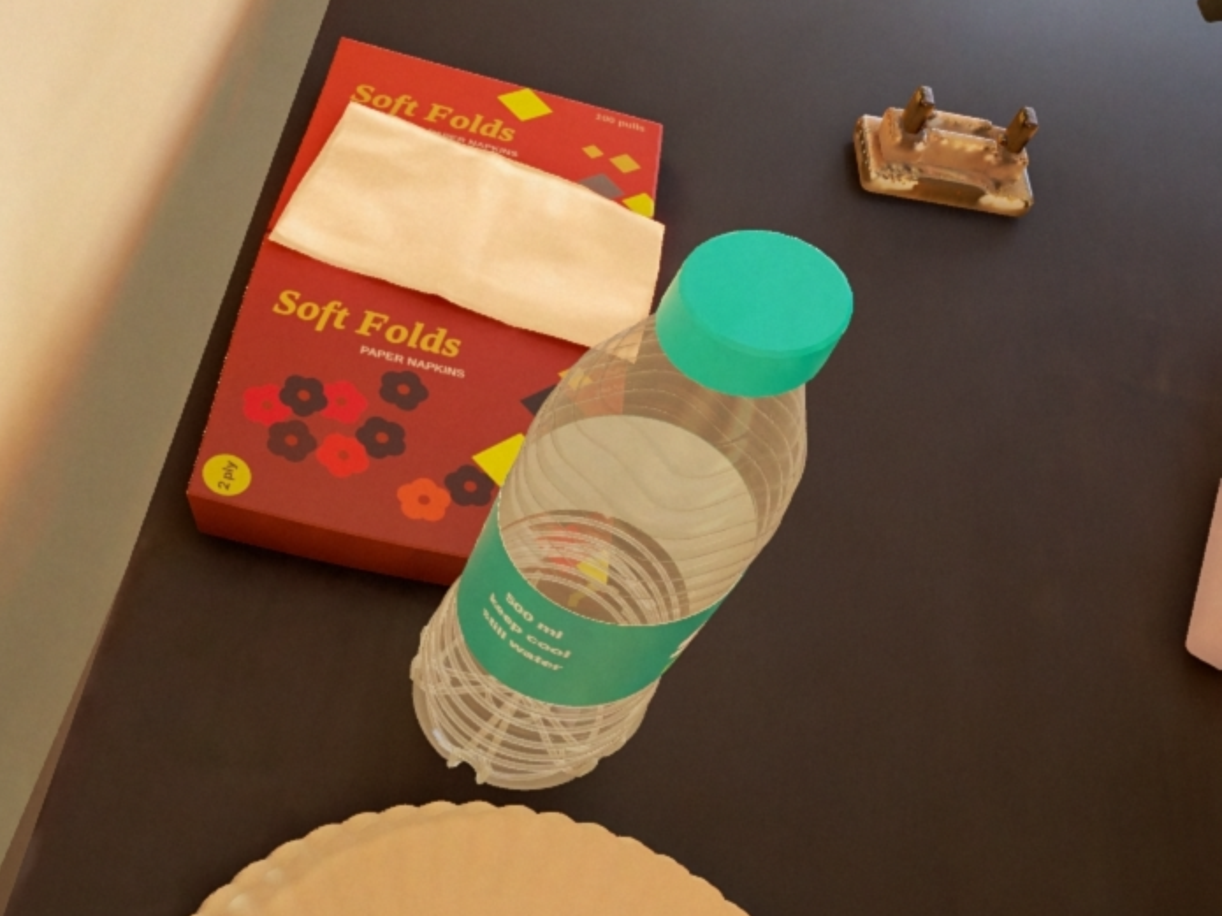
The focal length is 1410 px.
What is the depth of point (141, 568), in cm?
43.2
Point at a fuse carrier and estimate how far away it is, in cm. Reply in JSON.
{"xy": [911, 138], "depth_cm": 59.0}
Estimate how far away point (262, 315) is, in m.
0.466
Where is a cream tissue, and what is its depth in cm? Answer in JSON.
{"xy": [408, 189], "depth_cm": 51.0}
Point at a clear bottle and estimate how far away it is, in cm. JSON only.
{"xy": [593, 621], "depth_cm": 32.2}
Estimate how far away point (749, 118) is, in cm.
61.1
